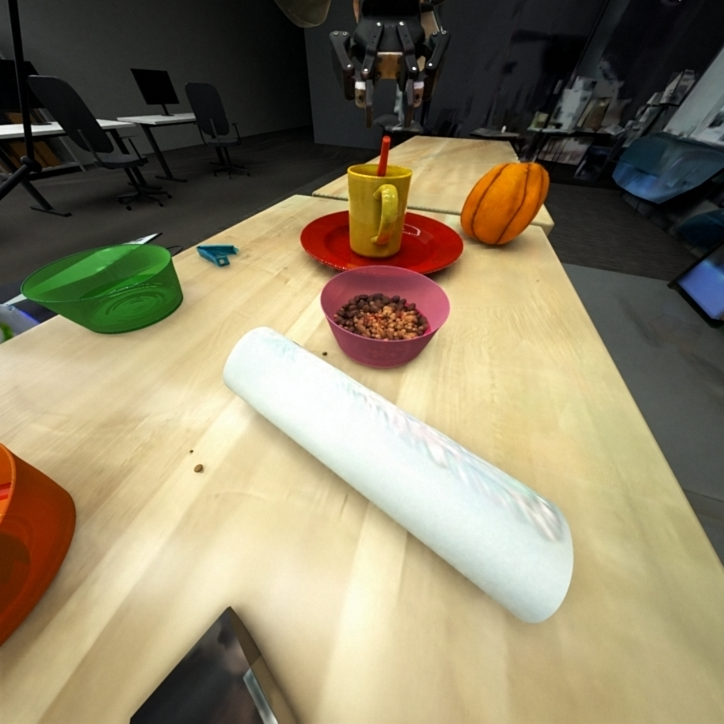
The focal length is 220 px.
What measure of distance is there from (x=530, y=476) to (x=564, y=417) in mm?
69

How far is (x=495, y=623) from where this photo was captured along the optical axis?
0.368 ft

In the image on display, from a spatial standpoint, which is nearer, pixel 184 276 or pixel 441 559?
pixel 441 559

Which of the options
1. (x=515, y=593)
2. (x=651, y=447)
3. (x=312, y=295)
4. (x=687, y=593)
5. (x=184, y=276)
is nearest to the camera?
(x=515, y=593)

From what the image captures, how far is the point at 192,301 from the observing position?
0.915ft

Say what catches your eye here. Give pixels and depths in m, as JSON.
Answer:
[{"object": "yellow mug", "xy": [384, 225], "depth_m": 0.278}, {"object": "pink bowl", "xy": [406, 279], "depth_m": 0.249}, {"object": "white paper roll", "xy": [457, 483], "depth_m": 0.103}, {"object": "orange pumpkin", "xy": [515, 205], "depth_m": 0.342}, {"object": "green bowl", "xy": [64, 287], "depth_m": 0.241}]

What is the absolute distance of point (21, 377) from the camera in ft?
0.66

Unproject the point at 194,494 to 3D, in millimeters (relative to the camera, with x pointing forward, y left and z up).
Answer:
(145, 108, -85)

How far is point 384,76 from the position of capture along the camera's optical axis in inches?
10.62

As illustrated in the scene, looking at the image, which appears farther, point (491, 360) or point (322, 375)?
point (491, 360)

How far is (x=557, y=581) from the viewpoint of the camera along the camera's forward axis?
84mm

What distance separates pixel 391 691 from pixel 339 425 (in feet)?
0.38

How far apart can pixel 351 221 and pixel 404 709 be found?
427mm

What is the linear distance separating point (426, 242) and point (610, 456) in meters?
0.37

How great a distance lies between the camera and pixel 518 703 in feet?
0.32

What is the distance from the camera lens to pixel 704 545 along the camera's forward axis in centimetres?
13.4

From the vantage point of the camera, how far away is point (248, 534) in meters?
0.13

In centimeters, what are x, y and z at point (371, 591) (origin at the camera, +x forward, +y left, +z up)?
(11.8, -0.5, -12.1)
